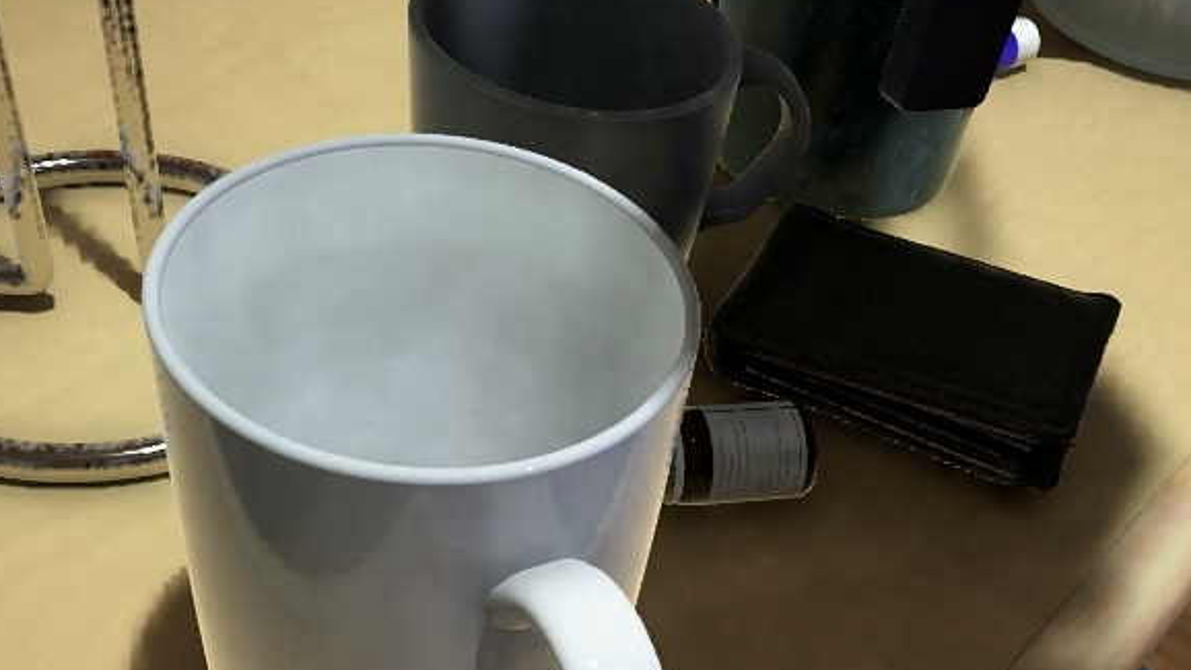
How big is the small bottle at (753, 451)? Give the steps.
Real size ≈ 3.6 cm
Edge pixels: (684, 456), (817, 448)
Apparent size = √((817 - 684)² + (456 - 448)²) = 133 px
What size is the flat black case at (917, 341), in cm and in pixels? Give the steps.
Real size ≈ 10.7 cm
Edge pixels: (737, 279), (1087, 400)
Apparent size = √((1087 - 737)² + (400 - 279)²) = 370 px
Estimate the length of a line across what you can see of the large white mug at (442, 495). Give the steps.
Real size ≈ 7.8 cm
Edge pixels: (171, 483), (661, 506)
Apparent size = √((661 - 171)² + (506 - 483)²) = 491 px
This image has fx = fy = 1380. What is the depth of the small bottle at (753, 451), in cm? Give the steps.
Distance = focal length · real size / apparent size = 1380 · 3.6 / 133 = 37.4 cm
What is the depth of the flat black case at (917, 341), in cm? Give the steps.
Distance = focal length · real size / apparent size = 1380 · 10.7 / 370 = 39.9 cm
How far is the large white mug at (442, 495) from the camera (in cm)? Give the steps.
Distance = focal length · real size / apparent size = 1380 · 7.8 / 491 = 21.9 cm
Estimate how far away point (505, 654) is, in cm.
23.2
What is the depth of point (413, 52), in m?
0.35
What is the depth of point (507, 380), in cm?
29.1
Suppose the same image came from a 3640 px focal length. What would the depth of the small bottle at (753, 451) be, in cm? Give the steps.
Distance = focal length · real size / apparent size = 3640 · 3.6 / 133 = 98.5 cm
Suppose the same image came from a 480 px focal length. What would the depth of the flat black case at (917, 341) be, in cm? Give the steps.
Distance = focal length · real size / apparent size = 480 · 10.7 / 370 = 13.9 cm
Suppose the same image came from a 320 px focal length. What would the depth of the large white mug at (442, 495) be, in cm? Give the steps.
Distance = focal length · real size / apparent size = 320 · 7.8 / 491 = 5.1 cm
